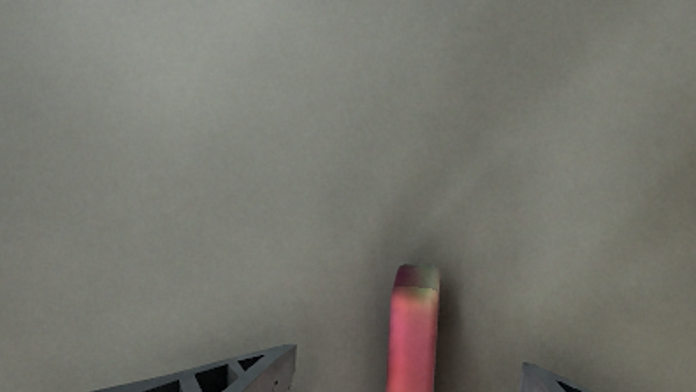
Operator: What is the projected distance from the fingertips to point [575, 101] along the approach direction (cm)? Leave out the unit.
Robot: 1.3
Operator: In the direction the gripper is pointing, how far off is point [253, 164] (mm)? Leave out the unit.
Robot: 12
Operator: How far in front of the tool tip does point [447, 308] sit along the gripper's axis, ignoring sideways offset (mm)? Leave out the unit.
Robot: 10
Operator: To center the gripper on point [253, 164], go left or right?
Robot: left
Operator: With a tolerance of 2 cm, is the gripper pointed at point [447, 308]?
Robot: Yes
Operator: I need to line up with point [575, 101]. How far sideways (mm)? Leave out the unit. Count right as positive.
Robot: 26
